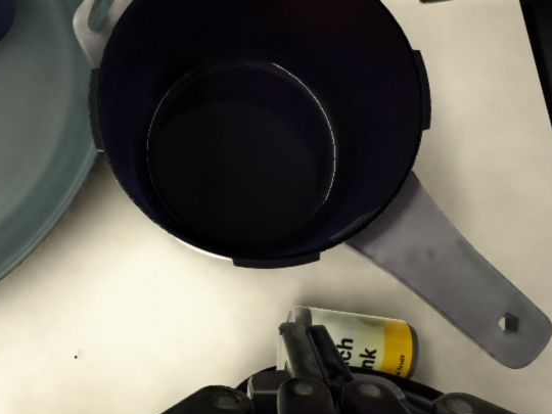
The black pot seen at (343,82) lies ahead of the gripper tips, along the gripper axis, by 97 mm.
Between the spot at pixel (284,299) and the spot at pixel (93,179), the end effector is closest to the spot at pixel (284,299).
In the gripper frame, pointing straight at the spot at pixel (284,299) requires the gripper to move down.
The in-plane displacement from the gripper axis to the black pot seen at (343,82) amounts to 33 mm to the right and 85 mm up.
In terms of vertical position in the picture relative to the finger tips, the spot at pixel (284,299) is further up.
